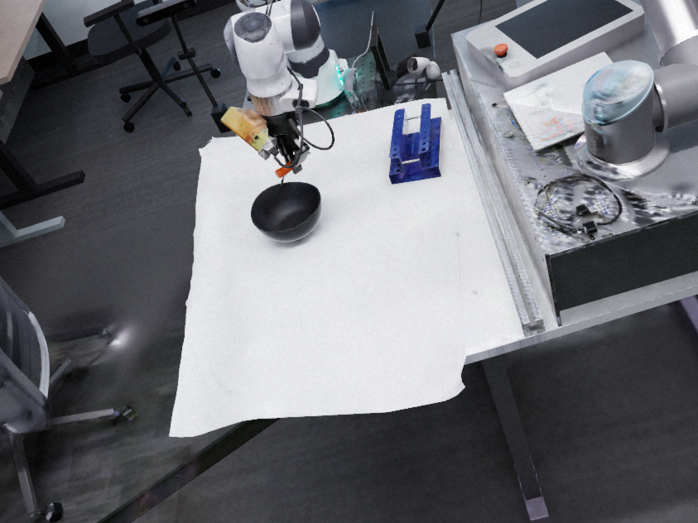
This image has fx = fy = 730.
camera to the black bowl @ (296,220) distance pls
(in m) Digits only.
1.77
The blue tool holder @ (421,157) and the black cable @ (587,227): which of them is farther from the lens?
blue tool holder
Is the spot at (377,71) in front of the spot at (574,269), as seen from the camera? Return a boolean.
False
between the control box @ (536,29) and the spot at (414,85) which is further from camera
spot at (414,85)
